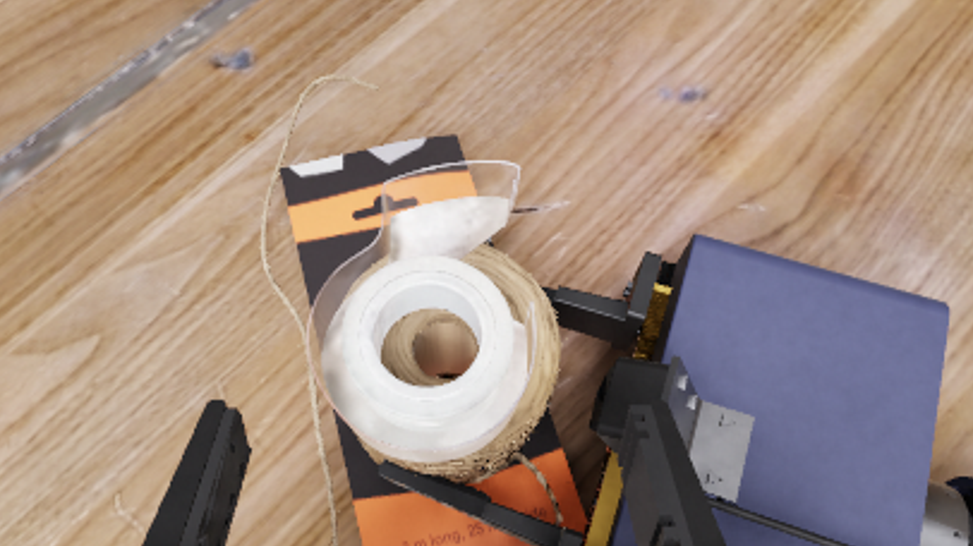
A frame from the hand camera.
**Question:** Need the left-right offset of the spot at (x=899, y=259) wrt the fingertips. Round it. Reply in plain English.
**Answer:** With respect to the gripper tips, the lateral displacement of the spot at (x=899, y=259) is 21 cm right.

**Question:** Measure the gap from the fingertips to the small white tape roll near (x=394, y=425). Round it. Reply in plain English.
**Answer:** Measured from the fingertips, the small white tape roll near (x=394, y=425) is 5 cm away.

**Question:** Depth reading at the spot at (x=899, y=259)? Round it. Reply in plain English.
**Answer:** Relative to the camera, the spot at (x=899, y=259) sits at a depth of 32 cm.

